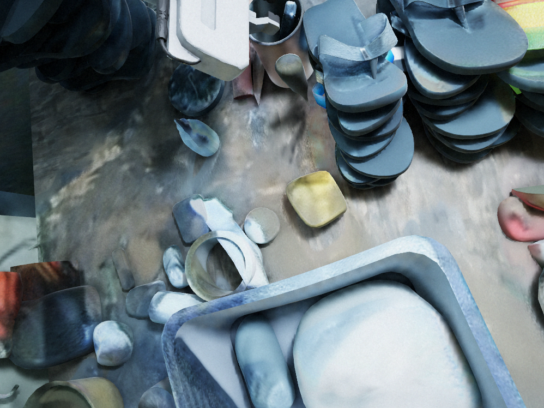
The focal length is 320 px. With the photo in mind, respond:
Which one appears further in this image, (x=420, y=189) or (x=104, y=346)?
(x=104, y=346)

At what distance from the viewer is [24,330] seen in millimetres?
459

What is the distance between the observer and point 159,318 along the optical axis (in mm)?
461

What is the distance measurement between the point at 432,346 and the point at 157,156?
19.06 inches

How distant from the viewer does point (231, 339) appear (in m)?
0.474

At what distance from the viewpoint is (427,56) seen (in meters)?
0.337

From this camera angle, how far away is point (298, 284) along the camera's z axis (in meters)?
0.346

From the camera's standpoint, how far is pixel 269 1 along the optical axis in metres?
0.386

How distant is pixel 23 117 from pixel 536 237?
2.028 m

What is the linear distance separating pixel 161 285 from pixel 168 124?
272 mm

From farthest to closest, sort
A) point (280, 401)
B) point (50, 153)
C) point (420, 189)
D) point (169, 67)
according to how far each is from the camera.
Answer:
point (50, 153) → point (169, 67) → point (420, 189) → point (280, 401)

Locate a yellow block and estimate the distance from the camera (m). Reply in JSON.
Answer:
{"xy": [310, 190], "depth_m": 0.436}

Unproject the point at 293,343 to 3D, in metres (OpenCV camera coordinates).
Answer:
(0.030, 0.197, 0.449)

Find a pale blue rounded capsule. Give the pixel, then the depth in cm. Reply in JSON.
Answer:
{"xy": [272, 376], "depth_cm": 40.7}

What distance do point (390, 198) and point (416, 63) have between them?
6.83 inches

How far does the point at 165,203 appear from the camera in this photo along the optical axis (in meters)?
0.536

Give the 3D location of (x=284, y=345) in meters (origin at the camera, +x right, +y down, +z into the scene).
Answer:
(0.017, 0.201, 0.452)

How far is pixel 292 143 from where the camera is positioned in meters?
0.490

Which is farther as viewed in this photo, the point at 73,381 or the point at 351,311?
the point at 73,381
